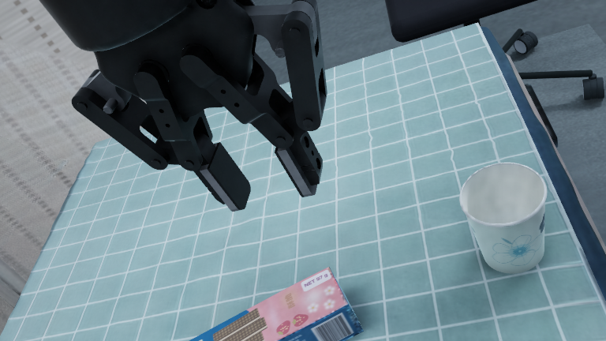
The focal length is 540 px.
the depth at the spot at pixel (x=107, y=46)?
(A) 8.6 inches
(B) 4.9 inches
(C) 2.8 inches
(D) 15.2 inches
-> A
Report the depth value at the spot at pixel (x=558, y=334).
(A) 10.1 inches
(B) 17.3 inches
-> B
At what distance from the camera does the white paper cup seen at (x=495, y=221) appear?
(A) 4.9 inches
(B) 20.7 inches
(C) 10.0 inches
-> B
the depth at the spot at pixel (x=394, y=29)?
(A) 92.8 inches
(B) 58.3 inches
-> B
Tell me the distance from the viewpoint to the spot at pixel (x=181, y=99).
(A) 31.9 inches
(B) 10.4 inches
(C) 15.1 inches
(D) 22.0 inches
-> B
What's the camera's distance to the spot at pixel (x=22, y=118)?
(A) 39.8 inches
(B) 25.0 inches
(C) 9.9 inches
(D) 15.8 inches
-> A
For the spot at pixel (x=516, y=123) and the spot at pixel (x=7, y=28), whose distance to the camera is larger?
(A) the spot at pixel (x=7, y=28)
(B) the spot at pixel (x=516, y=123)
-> A
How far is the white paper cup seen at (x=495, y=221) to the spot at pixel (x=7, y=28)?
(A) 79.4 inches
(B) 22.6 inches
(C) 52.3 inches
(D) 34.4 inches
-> D
